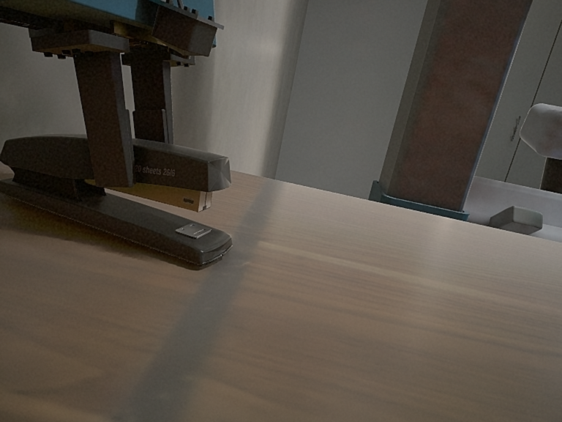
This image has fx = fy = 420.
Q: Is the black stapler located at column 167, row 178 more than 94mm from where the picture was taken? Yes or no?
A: Yes
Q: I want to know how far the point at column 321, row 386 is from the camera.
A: Roughly 157mm
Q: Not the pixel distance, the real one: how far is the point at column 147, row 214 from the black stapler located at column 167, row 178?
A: Roughly 41mm
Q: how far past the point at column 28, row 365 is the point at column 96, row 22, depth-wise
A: Roughly 73mm
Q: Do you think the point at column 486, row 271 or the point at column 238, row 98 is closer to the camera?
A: The point at column 486, row 271
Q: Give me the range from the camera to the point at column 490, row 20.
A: Roughly 595mm
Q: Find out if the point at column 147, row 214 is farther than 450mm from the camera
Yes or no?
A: No
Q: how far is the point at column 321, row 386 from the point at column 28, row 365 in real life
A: Roughly 101mm
